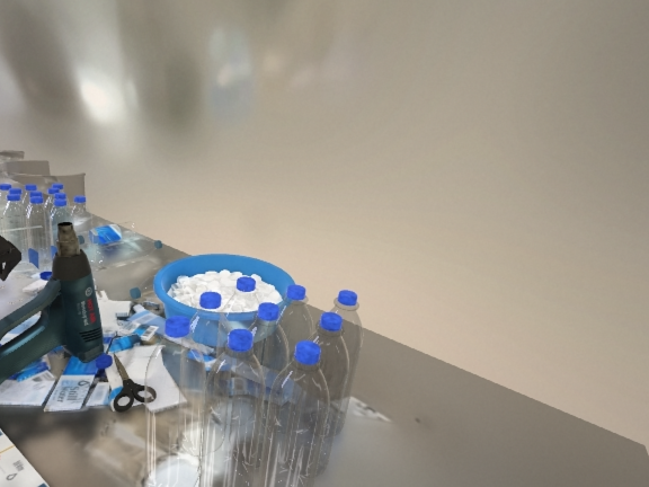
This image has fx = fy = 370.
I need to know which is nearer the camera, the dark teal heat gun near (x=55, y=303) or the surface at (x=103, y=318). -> The nearer one is the dark teal heat gun near (x=55, y=303).
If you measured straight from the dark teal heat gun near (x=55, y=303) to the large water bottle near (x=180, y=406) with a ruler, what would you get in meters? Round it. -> Roughly 0.36 meters in a straight line.
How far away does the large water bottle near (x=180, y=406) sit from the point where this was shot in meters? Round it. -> That's 0.42 meters.
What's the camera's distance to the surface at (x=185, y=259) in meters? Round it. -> About 0.94 meters from the camera.
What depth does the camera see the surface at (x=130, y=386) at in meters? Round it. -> Roughly 0.62 meters from the viewpoint.
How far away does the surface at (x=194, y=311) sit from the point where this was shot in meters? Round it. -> Roughly 0.72 meters.
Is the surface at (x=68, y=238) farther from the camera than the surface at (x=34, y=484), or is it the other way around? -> The surface at (x=68, y=238) lies farther out.
